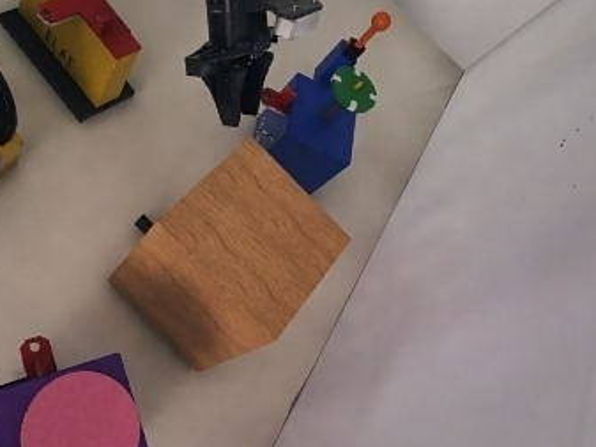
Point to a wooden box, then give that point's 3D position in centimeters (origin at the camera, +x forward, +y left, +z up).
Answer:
(216, 255), at (51.4, 7.7, -3.0)

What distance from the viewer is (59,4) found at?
23.91 inches

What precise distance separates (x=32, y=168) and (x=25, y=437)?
375 millimetres

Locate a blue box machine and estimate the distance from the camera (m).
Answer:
(322, 121), 0.757 m

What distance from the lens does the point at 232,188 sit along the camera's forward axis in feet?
1.813

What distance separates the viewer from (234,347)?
563 millimetres

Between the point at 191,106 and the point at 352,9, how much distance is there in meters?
0.453

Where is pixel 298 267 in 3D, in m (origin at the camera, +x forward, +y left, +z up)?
(0.558, 0.003, -0.044)

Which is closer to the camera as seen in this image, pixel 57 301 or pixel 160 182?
pixel 57 301

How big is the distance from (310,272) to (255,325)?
84mm

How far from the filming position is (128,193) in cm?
69.4

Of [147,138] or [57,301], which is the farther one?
[147,138]

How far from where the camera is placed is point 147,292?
0.594 m

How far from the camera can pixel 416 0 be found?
115.2 centimetres

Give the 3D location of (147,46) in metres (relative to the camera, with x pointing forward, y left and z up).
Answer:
(0.800, 0.223, 0.259)

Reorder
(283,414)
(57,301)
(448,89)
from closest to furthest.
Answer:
(57,301) < (283,414) < (448,89)

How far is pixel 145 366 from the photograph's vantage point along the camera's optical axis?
624 millimetres

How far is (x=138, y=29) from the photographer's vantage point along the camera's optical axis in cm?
80.3

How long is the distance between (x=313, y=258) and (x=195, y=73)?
223 millimetres
